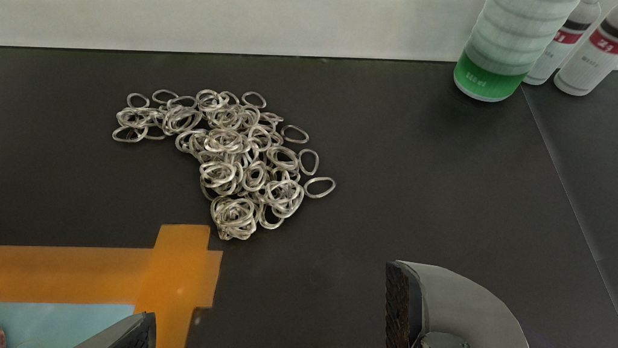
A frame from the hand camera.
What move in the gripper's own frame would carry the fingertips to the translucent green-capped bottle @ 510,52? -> 19.1 cm right, 15.9 cm up, 17.5 cm forward
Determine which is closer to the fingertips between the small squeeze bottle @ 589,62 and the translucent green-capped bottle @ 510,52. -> the translucent green-capped bottle
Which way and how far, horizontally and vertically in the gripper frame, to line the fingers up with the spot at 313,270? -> 1.5 cm right, 2.4 cm down
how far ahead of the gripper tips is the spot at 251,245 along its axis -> roughly 14.6 cm
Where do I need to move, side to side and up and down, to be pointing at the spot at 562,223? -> 22.4 cm right, 0.9 cm up
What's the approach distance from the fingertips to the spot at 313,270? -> roughly 13.6 cm
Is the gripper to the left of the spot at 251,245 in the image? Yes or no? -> no
